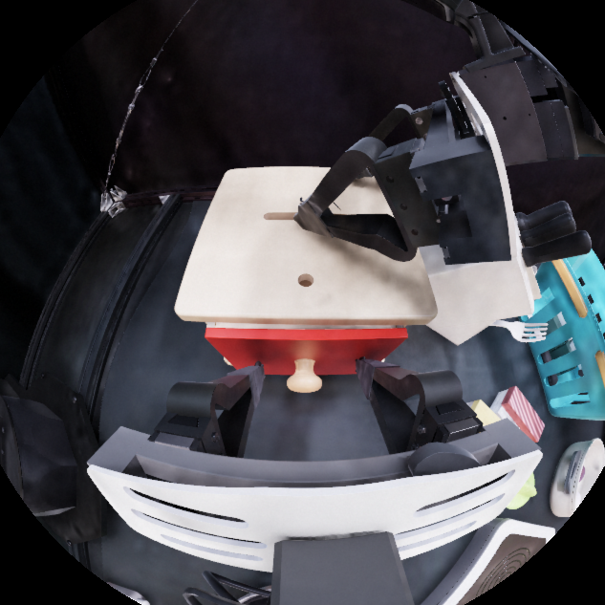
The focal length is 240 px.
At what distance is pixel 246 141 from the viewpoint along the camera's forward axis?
0.265 metres

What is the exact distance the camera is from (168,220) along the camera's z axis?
30.5 centimetres

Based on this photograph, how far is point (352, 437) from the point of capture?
0.591ft

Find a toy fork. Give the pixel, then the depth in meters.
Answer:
(510, 326), 0.156 meters

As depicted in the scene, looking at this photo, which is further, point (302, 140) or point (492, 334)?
point (302, 140)

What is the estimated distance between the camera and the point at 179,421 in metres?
0.071

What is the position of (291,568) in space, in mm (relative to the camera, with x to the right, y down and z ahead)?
(-2, 57, 27)

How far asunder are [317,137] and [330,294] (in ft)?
0.809

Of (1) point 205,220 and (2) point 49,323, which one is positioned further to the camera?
(2) point 49,323

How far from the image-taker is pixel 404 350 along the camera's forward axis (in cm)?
22.0

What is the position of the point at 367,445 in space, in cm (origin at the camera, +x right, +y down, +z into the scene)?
(5.7, 12.5, 17.6)

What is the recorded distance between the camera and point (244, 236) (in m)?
0.142

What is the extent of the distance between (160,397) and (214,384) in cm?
16.2

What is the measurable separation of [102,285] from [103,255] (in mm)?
67

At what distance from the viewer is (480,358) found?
21.2 cm

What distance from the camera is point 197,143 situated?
26.4 centimetres

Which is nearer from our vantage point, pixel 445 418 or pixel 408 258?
pixel 445 418

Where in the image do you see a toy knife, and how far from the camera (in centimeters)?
(558, 247), 8.9 centimeters

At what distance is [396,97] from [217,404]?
33.0cm
